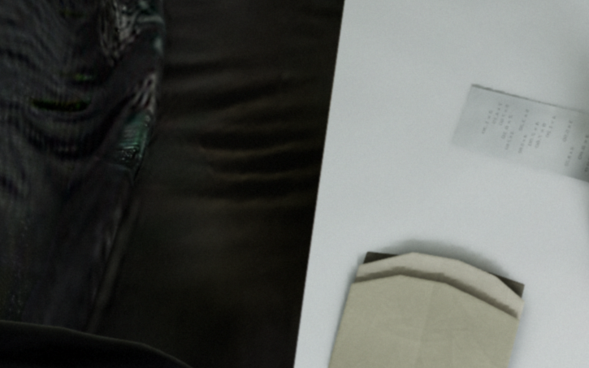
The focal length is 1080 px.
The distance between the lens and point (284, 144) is 1.41m.
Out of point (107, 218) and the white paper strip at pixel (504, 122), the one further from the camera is point (107, 218).
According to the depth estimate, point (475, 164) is 1.09m from the camera.
